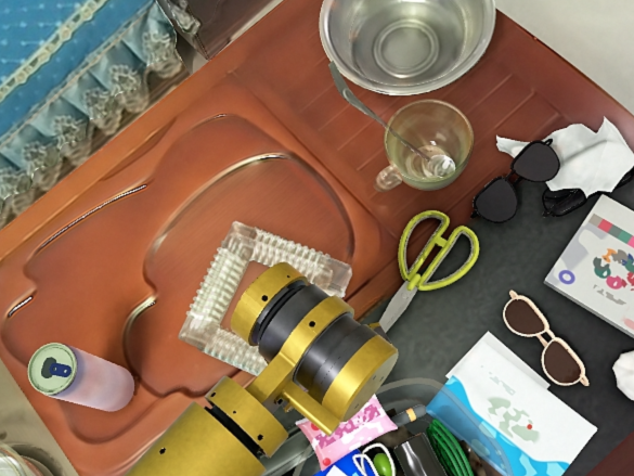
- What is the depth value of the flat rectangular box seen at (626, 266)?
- approximately 924 mm
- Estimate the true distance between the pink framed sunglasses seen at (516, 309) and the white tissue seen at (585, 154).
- approximately 212 mm
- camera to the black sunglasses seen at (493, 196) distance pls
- approximately 966 mm
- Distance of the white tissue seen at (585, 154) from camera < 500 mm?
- no
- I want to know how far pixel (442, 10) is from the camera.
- approximately 1074 mm
